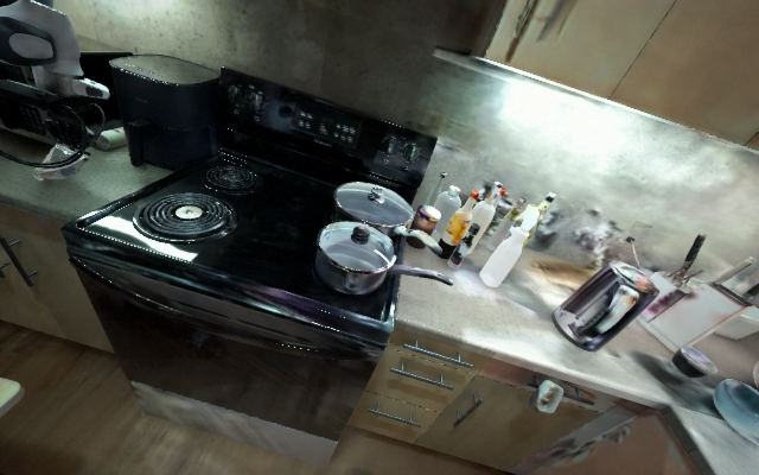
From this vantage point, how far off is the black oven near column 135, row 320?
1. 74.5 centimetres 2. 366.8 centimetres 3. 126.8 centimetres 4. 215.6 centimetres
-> 1
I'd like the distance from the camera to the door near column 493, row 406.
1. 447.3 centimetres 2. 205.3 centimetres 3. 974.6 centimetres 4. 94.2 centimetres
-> 4
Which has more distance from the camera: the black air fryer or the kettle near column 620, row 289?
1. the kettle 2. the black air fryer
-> 2
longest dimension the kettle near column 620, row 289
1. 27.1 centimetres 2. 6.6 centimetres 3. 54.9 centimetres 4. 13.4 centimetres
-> 1
